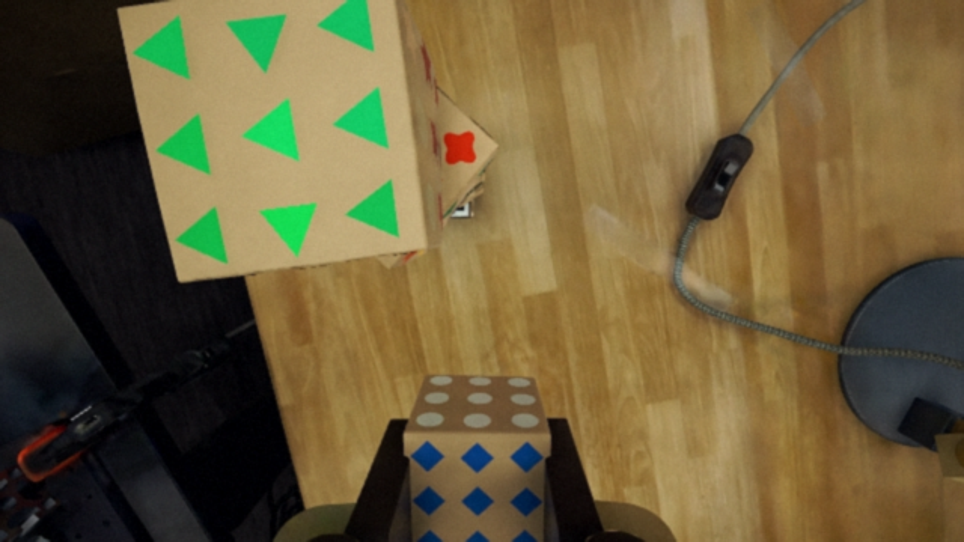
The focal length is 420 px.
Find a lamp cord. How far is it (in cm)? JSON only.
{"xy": [731, 318], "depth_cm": 30.5}
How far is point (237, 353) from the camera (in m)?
1.086
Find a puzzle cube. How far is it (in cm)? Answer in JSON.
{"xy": [354, 115], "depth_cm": 8.5}
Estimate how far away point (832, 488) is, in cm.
34.1
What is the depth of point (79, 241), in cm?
104.8
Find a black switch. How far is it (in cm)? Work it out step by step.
Location: (707, 202)
Opposite edges: (698, 217), (740, 135)
Apparent span = √((740 − 698)² + (217 − 135)²) = 92 px
True span ≈ 6.1 cm
Depth = focal length × true span ÷ apparent span = 420 × 6.1 ÷ 92 = 27.8 cm
